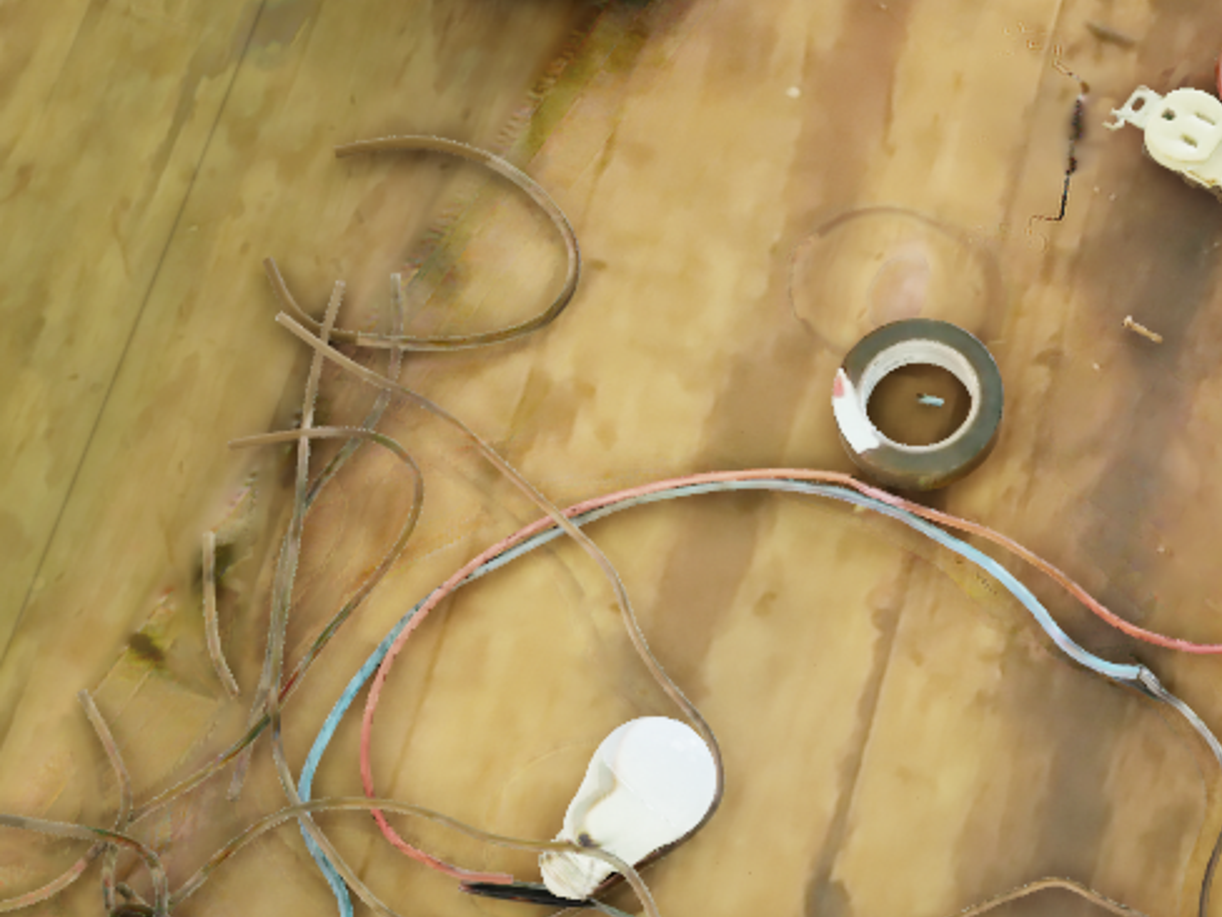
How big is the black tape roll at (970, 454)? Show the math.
True size ≈ 7.0 cm
Edge pixels: (919, 318), (919, 490)
Apparent size = 490 - 318 = 172 px
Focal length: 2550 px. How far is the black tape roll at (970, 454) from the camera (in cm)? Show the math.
Distance = focal length × true size / apparent size = 2550 × 7.0 / 172 = 103.8 cm
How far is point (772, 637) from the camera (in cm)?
99.3
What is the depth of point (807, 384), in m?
1.032
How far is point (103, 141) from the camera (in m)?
1.097
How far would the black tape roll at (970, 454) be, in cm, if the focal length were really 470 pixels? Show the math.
Distance = focal length × true size / apparent size = 470 × 7.0 / 172 = 19.1 cm
